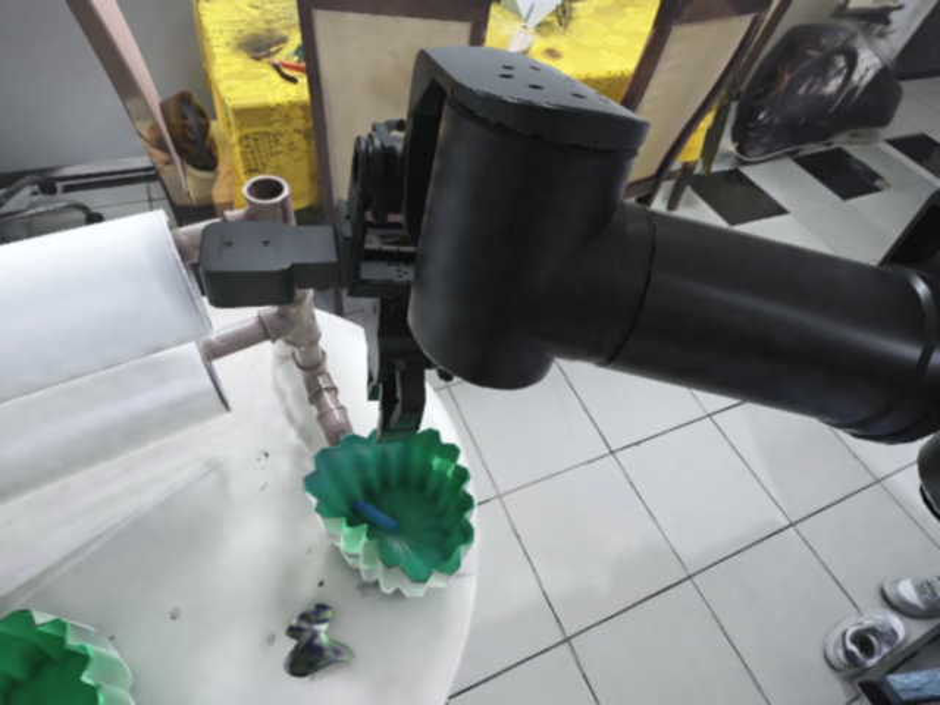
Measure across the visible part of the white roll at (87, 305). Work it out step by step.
Physical size ~ 9.4 cm
Edge pixels: (64, 232), (107, 368)
Apparent size = sqrt((107 - 64)**2 + (368 - 232)**2) = 143 px
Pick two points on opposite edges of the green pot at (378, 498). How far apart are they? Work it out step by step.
Physical size ~ 14.0 cm
Edge pixels: (366, 437), (437, 587)
Apparent size = sqrt((437 - 366)**2 + (587 - 437)**2) = 166 px
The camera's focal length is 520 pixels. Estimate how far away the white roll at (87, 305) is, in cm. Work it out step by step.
Depth = focal length * physical size / apparent size = 520 * 9.4 / 143 = 34.2 cm
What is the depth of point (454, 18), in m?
1.081
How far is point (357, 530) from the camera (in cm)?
42.3
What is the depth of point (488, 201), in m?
0.187
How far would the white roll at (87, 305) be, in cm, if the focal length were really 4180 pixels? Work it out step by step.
Depth = focal length * physical size / apparent size = 4180 * 9.4 / 143 = 274.8 cm
